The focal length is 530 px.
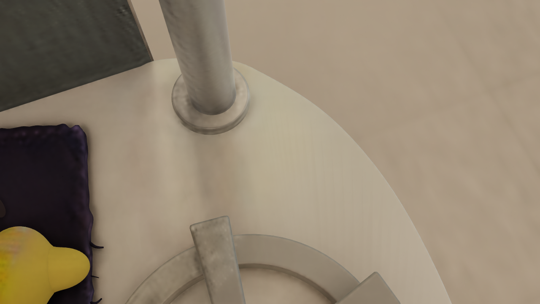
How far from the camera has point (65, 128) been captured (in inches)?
10.48

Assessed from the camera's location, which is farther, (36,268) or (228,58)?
(228,58)

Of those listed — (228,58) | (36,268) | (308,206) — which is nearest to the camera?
(36,268)

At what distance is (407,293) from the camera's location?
24.4cm

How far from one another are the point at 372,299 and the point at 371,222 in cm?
4.6

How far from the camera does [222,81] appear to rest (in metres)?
0.24

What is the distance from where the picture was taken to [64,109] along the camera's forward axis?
0.28 m

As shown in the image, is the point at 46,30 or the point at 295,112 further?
the point at 295,112

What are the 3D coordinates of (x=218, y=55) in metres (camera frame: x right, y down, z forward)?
(-0.022, -0.041, 0.224)

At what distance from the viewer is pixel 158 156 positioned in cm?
26.9

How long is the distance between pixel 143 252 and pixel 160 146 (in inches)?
2.16

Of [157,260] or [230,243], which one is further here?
[157,260]

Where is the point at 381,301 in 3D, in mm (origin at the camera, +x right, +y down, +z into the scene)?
(47, 62, 220)

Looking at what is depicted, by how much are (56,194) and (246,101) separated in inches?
4.10

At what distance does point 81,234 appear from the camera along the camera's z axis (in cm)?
24.4

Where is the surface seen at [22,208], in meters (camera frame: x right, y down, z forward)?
(-0.117, 0.027, 0.249)

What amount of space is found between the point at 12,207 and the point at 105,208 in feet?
0.14

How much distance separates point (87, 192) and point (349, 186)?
0.425 ft

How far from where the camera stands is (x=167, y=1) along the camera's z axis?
0.617 feet

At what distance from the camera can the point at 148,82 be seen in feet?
0.94

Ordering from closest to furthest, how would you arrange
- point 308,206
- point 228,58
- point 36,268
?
point 36,268
point 228,58
point 308,206

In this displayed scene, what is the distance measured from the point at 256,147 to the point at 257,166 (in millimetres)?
10

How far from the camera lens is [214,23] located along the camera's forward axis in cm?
20.4
